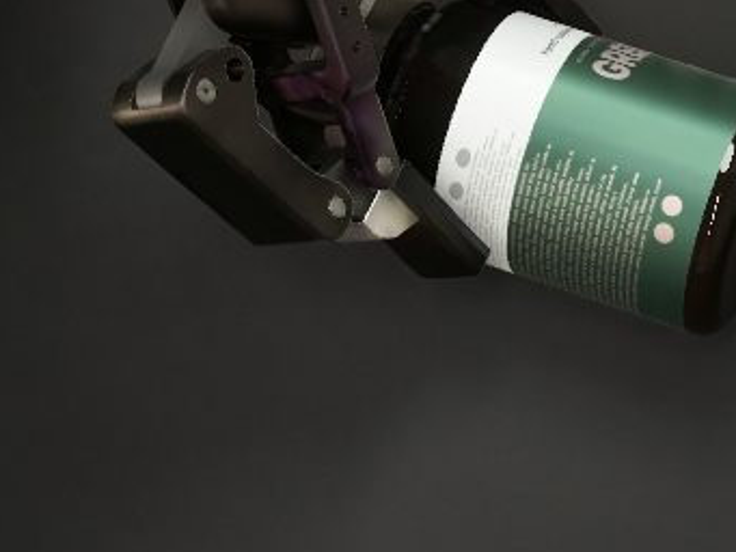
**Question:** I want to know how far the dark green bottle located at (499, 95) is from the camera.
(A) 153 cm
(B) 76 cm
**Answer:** (B) 76 cm

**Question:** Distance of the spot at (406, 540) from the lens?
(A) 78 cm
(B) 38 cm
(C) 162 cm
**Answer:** (A) 78 cm

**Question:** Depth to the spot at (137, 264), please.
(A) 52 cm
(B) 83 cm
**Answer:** (B) 83 cm

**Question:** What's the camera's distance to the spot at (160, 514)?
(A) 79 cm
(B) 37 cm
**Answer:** (A) 79 cm

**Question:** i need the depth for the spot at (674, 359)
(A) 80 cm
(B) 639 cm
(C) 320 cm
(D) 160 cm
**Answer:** (A) 80 cm

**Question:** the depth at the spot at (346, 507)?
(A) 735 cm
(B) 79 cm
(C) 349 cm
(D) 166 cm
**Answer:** (B) 79 cm

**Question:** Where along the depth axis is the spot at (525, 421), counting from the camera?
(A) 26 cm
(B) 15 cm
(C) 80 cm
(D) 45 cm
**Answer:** (C) 80 cm

